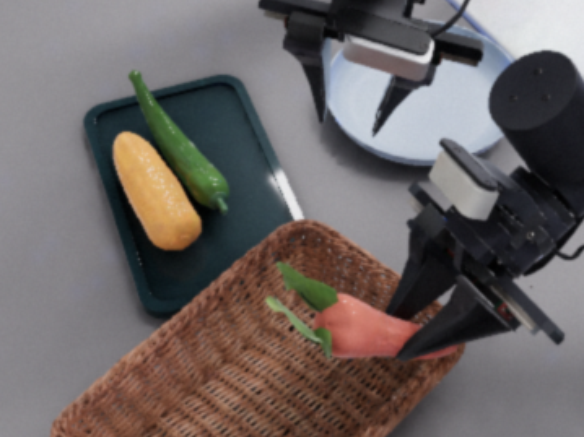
In this photo, of the corn and the carrot, the one closer to the camera is the carrot.
The distance of the corn at pixel (169, 208) from the carrot at pixel (353, 328) is about 30.0 centimeters.
The estimated width of the corn is 4.7 centimeters.
The depth of the green vegetable is 97.1 centimeters.
